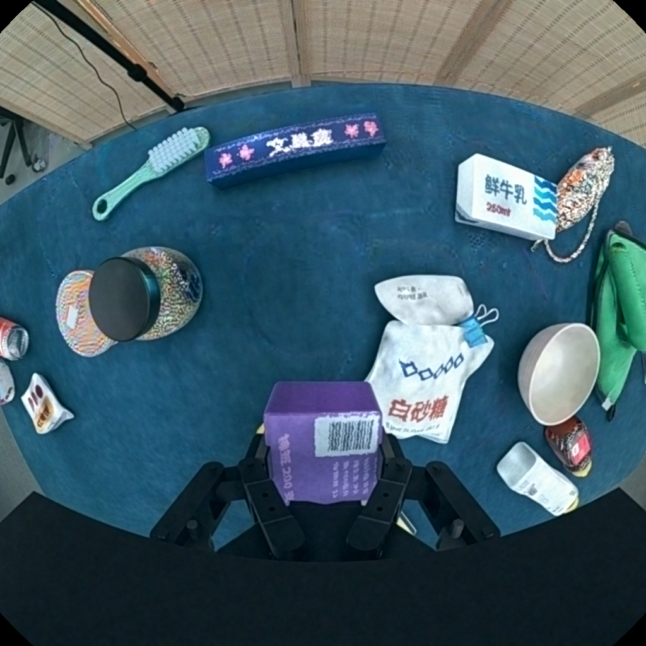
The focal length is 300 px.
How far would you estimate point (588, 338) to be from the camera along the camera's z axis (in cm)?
24.6

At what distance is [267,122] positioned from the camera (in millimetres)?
253

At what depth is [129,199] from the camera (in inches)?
10.45

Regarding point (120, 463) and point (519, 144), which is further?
point (120, 463)

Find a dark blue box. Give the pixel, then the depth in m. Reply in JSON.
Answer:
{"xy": [232, 161], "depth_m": 0.226}

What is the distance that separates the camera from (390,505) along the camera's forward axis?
0.333 ft

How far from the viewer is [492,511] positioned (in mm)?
356

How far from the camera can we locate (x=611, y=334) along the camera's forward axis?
0.265m

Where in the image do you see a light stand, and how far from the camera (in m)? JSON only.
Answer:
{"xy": [175, 103], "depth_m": 0.710}

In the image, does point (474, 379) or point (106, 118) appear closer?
point (474, 379)

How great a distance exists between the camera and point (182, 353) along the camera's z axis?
0.301 meters

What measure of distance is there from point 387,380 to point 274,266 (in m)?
0.150

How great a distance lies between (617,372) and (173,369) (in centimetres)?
60.7

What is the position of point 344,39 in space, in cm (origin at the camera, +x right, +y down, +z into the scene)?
(6.4, -83.3, 59.6)

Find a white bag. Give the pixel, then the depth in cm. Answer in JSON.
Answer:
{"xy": [433, 371], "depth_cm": 23.8}

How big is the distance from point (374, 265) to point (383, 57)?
0.877m

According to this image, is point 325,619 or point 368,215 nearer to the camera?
point 325,619

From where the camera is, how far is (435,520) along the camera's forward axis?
113 mm

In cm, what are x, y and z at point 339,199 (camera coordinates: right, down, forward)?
(1.6, -11.8, 27.0)

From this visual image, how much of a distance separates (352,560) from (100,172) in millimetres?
420
